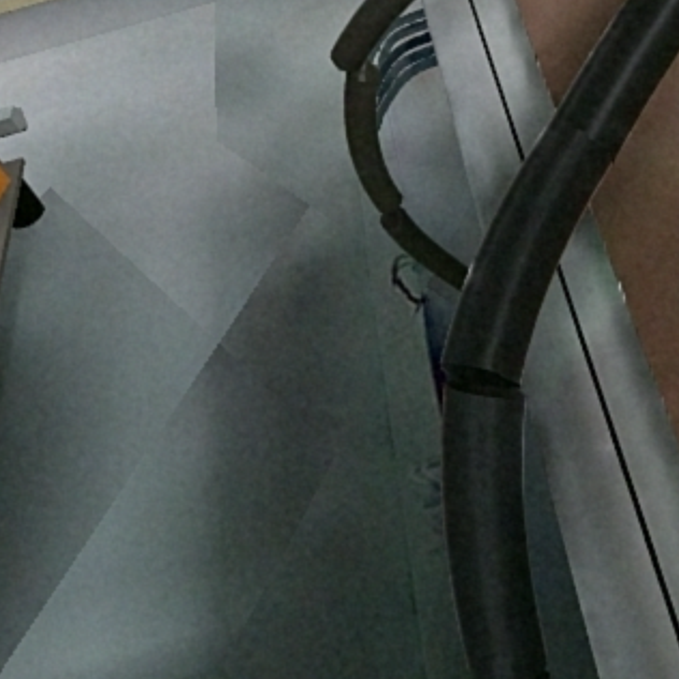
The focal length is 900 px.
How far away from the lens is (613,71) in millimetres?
111

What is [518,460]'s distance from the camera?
0.360ft

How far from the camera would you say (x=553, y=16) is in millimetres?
152

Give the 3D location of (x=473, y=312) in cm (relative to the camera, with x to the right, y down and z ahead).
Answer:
(1.6, -0.3, 10.8)

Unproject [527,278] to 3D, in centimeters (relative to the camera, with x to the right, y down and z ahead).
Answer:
(2.3, -0.7, 10.8)

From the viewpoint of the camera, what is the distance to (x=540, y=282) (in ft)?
0.357

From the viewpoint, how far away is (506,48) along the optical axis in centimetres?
15.8

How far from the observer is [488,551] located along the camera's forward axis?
11.0 centimetres

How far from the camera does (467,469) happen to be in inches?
4.27

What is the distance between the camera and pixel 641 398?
11.3 cm

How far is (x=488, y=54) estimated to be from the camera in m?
0.158

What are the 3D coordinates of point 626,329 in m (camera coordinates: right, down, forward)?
(0.039, -0.001, 0.119)
